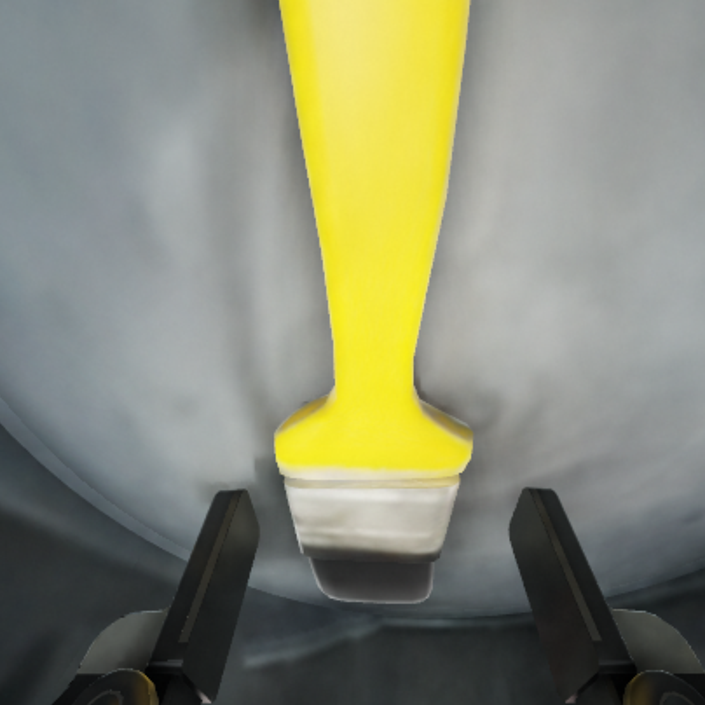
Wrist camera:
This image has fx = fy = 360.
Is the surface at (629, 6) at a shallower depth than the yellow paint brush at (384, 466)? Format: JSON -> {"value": true}
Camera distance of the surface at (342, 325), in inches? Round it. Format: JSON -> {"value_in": 3}
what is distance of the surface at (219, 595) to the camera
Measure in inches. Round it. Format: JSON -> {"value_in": 3}
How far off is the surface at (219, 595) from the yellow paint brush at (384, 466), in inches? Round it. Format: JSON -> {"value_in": 2}
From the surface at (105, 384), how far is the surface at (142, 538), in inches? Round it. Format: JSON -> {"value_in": 3}
